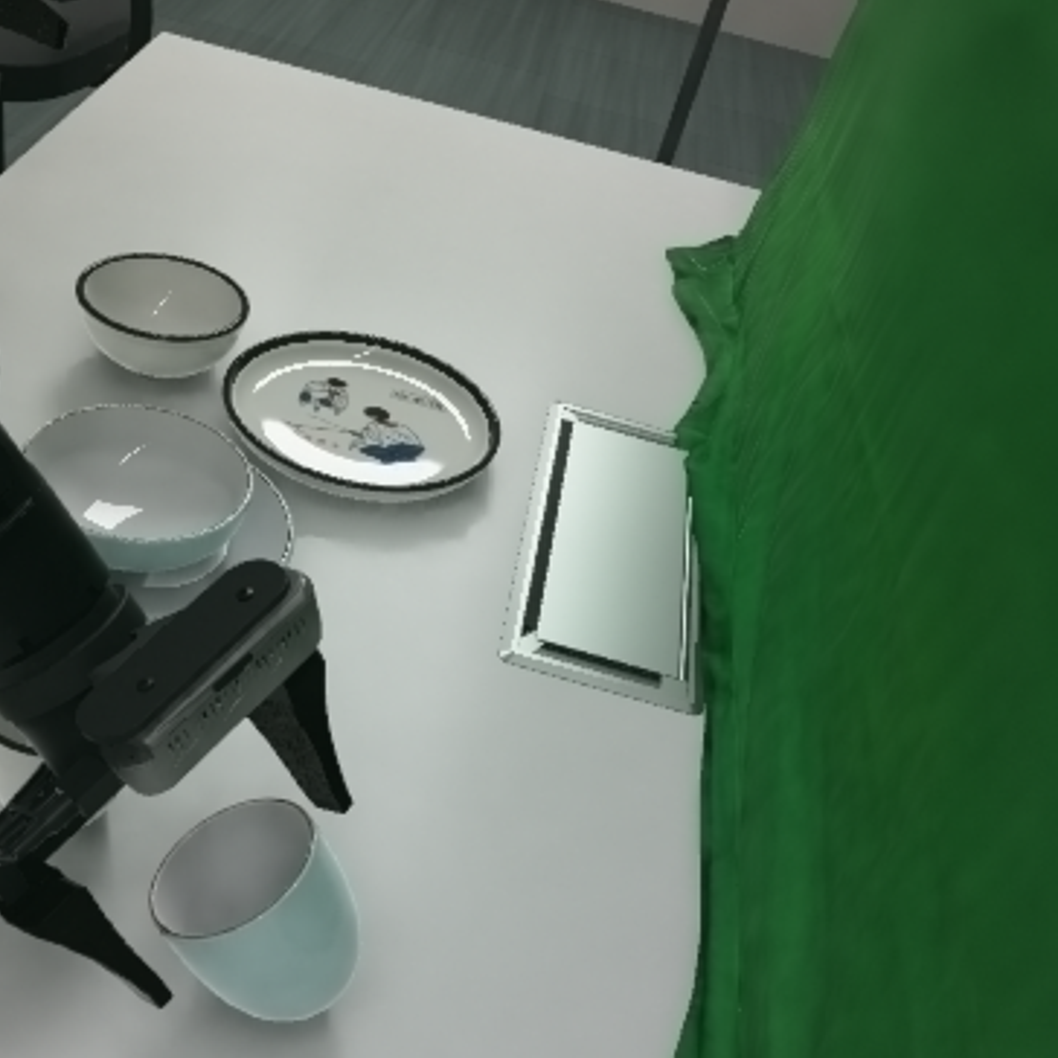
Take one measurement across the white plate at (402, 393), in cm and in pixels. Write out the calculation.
True span ≈ 18.4 cm
Edges: (223, 382), (496, 450)
Span in pixels = sqrt((496 - 223)^2 + (450 - 382)^2) = 281 px
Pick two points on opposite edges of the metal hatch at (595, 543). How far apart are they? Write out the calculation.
True span ≈ 9.7 cm
Edges: (540, 533), (688, 562)
Span in pixels = sqrt((688 - 540)^2 + (562 - 533)^2) = 151 px
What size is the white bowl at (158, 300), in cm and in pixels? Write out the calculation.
True span ≈ 10.9 cm
Edges: (81, 316), (249, 316)
Span in pixels = 249 - 81 = 168 px
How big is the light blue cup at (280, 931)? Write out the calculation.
True span ≈ 9.0 cm
Edges: (197, 825), (333, 1000)
Span in pixels = sqrt((333 - 197)^2 + (1000 - 825)^2) = 222 px
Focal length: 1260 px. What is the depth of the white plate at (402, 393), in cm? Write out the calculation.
Distance from the camera = focal length * true span / span in pixels = 1260 * 18.4 / 281 = 82.5 cm
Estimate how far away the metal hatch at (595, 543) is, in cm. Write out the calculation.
Distance from the camera = focal length * true span / span in pixels = 1260 * 9.7 / 151 = 80.9 cm
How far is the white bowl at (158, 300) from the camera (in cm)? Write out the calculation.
Distance from the camera = focal length * true span / span in pixels = 1260 * 10.9 / 168 = 81.8 cm
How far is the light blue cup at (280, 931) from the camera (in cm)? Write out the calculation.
Distance from the camera = focal length * true span / span in pixels = 1260 * 9.0 / 222 = 51.1 cm
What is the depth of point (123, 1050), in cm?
50.5
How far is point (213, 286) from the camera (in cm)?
87.2
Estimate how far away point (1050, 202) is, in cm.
50.4
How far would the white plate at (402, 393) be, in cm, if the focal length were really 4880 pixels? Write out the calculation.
Distance from the camera = focal length * true span / span in pixels = 4880 * 18.4 / 281 = 319.5 cm
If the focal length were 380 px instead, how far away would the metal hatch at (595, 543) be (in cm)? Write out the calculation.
Distance from the camera = focal length * true span / span in pixels = 380 * 9.7 / 151 = 24.4 cm
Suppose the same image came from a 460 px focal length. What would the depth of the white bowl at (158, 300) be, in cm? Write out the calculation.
Distance from the camera = focal length * true span / span in pixels = 460 * 10.9 / 168 = 29.8 cm
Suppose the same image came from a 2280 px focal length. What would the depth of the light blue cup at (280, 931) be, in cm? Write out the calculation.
Distance from the camera = focal length * true span / span in pixels = 2280 * 9.0 / 222 = 92.4 cm
